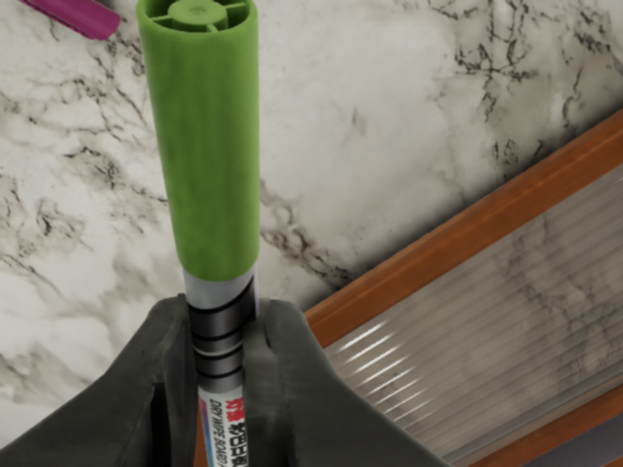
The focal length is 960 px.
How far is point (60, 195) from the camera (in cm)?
40.7
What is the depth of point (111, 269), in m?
0.44
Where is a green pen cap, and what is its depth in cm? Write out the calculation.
Pixel: (215, 93)
Opposite edges: (157, 141), (259, 139)
Apparent span = √((259 − 157)² + (141 − 139)²) = 102 px
Actual span ≈ 1.1 cm
Depth = focal length × actual span / apparent span = 960 × 1.1 / 102 = 10.4 cm
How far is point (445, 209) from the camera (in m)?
0.44
